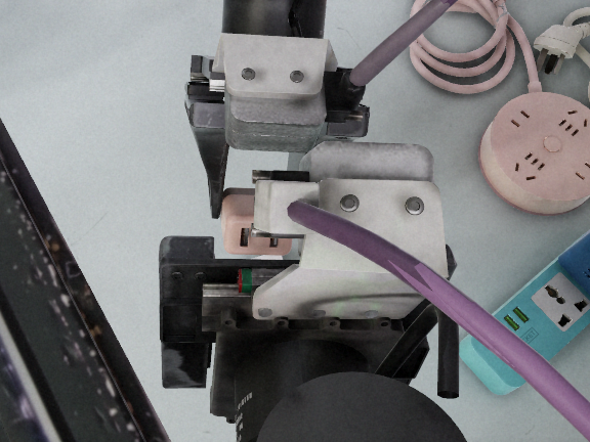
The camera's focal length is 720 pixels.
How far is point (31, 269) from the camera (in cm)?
57.4
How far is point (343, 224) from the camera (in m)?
0.188
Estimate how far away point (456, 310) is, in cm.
15.9
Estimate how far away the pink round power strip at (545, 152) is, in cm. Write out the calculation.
Physical span ≈ 10.6 cm
Edges: (500, 198), (589, 109)
Apparent span = sqrt((589 - 500)^2 + (198 - 109)^2) = 126 px
Depth = focal length * physical span / apparent span = 720 * 10.6 / 126 = 60.6 cm
